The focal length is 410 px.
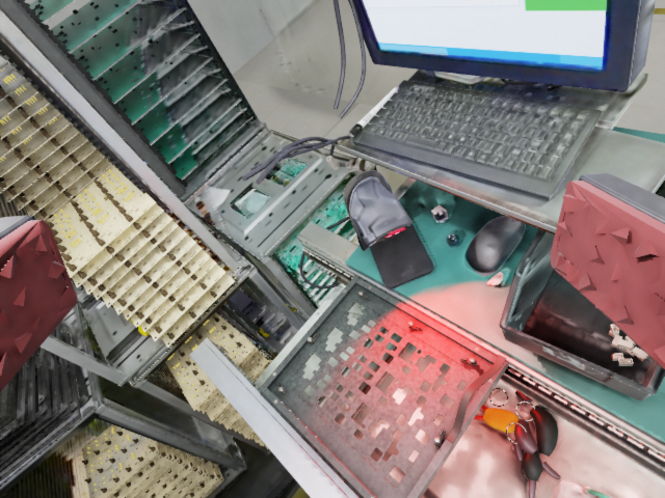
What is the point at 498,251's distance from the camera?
1.895 ft

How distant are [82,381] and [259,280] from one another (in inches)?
15.97

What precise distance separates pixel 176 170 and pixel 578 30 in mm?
920

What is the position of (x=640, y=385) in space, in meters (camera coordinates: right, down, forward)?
(0.296, 0.131, 0.395)

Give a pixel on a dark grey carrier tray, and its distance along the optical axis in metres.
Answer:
[290,398], 0.602 metres

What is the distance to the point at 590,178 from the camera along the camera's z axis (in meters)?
0.068

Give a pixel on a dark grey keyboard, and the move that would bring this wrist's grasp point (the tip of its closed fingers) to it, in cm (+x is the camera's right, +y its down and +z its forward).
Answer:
(533, 129), offset (25.0, -14.6, 43.1)

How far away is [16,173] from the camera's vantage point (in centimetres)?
69.1

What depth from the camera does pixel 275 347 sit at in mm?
1372

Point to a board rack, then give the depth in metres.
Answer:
[144, 177], 0.644 metres

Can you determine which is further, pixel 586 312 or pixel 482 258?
pixel 482 258

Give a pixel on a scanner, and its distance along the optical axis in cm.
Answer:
[384, 217], 52.1 cm

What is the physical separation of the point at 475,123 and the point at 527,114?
63 mm

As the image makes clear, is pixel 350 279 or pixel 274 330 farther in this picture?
pixel 274 330

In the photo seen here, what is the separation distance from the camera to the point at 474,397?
1.649ft

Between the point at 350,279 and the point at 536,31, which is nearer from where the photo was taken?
the point at 536,31

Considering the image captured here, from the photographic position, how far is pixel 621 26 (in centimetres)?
36.9

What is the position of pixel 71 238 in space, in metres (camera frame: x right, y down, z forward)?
(-0.422, -0.018, 0.664)

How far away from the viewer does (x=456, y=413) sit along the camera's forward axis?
1.663 ft

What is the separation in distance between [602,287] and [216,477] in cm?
126.5

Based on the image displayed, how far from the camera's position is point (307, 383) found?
0.609m
